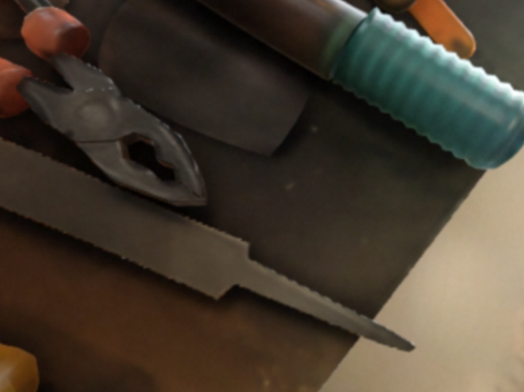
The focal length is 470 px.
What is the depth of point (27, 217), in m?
0.18
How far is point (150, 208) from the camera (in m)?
0.18
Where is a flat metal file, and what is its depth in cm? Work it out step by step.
Location: (55, 197)
Edges: (157, 273), (182, 215)
Size in pixels = √((182 - 157)² + (273 - 215)²) = 63 px
True size ≈ 2.4 cm
Depth = focal length × true size / size in pixels = 470 × 2.4 / 63 = 17.9 cm
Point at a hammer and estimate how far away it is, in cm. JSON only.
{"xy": [418, 65], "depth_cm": 17.4}
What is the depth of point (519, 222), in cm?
98.2
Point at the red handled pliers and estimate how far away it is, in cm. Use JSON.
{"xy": [86, 119], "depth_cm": 18.1}
